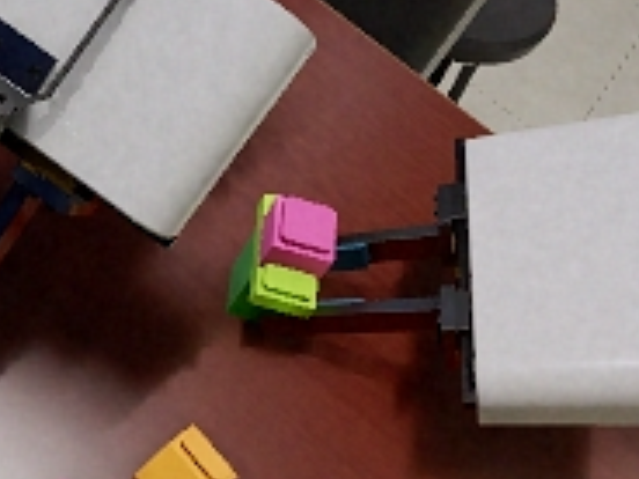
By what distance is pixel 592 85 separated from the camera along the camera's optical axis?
211.7 cm

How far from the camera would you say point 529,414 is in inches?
16.38

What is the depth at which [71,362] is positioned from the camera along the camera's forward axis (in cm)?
42.1

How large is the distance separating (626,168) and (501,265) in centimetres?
7.5

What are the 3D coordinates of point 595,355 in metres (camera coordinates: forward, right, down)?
(0.404, 0.114, 0.052)

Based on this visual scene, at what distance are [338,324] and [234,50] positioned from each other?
0.637ft

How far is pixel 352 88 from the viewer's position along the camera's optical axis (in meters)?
0.621

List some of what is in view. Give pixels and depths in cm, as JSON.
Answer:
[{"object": "lime green flat plate", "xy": [296, 286], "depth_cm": 44.0}, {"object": "pink brick", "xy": [303, 227], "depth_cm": 43.7}]

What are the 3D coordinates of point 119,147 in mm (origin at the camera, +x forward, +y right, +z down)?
(310, -71, -33)

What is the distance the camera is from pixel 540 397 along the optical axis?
1.335 feet

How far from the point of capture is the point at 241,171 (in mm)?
540

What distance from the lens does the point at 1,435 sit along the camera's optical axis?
384mm

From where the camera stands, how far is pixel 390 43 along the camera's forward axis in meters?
0.742

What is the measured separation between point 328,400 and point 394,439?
4.1 cm
